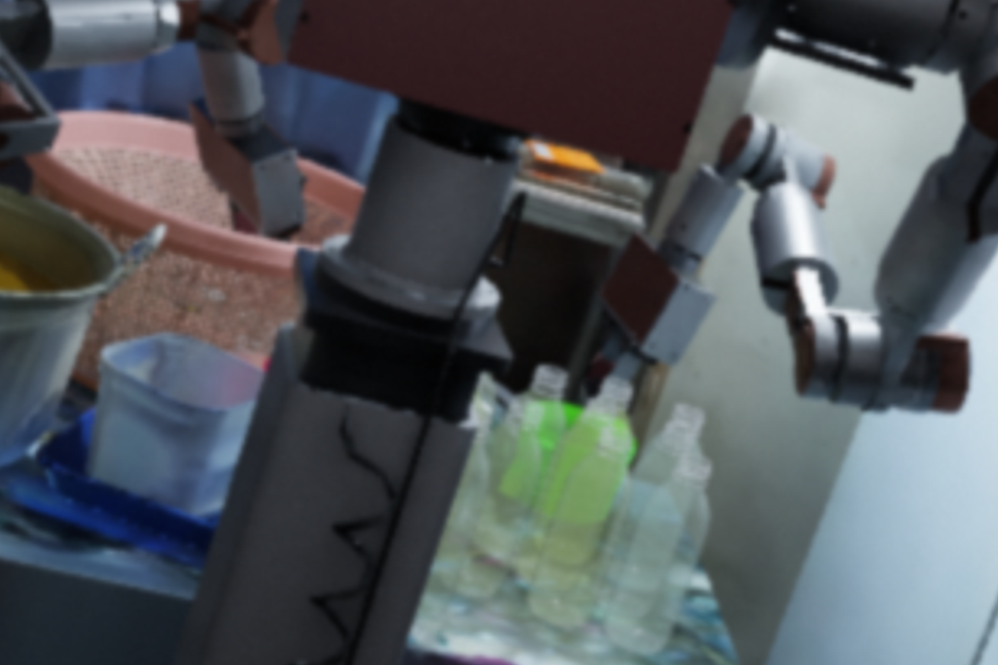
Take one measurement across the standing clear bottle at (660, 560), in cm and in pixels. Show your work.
True size ≈ 17.9 cm
Edges: (629, 648), (697, 456)
Size in the image = √((697 - 629)² + (648 - 456)²) = 204 px
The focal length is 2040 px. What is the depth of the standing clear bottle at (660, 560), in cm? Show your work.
Distance from the camera = focal length × true size / size in the image = 2040 × 17.9 / 204 = 179.0 cm
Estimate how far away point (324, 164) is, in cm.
225.7
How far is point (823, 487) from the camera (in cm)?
246.8
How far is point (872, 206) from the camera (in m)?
2.40
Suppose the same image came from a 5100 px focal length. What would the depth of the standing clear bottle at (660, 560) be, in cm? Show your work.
Distance from the camera = focal length × true size / size in the image = 5100 × 17.9 / 204 = 447.5 cm
